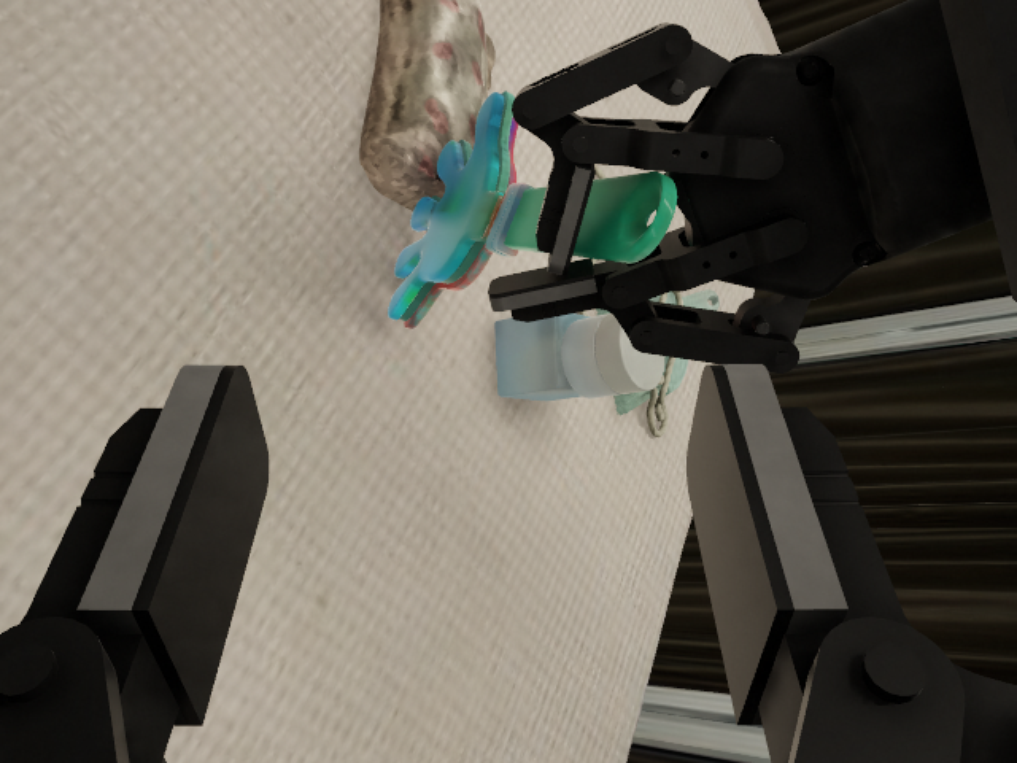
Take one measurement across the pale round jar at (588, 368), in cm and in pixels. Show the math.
True size: about 5.0 cm
Edges: (579, 319), (594, 398)
Size in pixels = sqrt((594 - 579)^2 + (398 - 319)^2) = 80 px
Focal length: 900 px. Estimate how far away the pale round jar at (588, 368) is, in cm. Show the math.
Distance = focal length * true size / size in pixels = 900 * 5.0 / 80 = 56.2 cm
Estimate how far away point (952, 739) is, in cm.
7.3
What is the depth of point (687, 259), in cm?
29.7
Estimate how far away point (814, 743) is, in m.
0.073
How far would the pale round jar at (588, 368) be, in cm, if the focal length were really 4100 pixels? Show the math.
Distance = focal length * true size / size in pixels = 4100 * 5.0 / 80 = 256.2 cm
